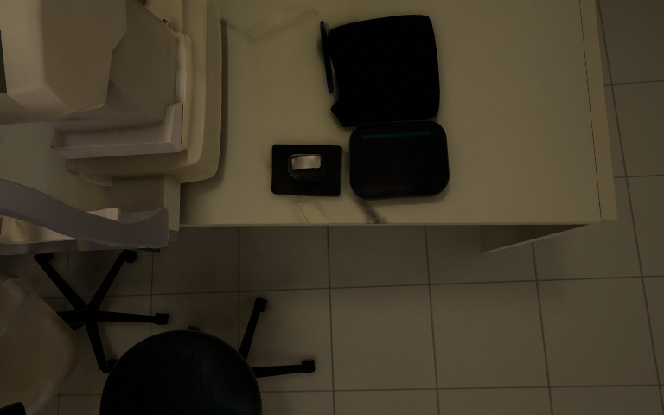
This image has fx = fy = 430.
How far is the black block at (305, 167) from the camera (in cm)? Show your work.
Real size ~ 6.3 cm
Endpoints: (288, 167), (324, 167)
Size in pixels = 324 - 288 = 36 px
Depth = focal length * real size / size in pixels = 430 * 6.3 / 36 = 75.2 cm
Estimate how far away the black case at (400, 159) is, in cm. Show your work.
Real size ~ 16.6 cm
Endpoints: (349, 162), (448, 157)
Size in pixels = sqrt((448 - 349)**2 + (162 - 157)**2) = 99 px
Depth = focal length * real size / size in pixels = 430 * 16.6 / 99 = 72.1 cm
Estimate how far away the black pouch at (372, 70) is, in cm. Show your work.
Real size ~ 18.9 cm
Endpoints: (335, 74), (438, 65)
Size in pixels = sqrt((438 - 335)**2 + (74 - 65)**2) = 103 px
Depth = focal length * real size / size in pixels = 430 * 18.9 / 103 = 78.9 cm
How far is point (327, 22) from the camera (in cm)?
84.3
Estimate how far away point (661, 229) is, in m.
1.50
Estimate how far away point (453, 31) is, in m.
0.82
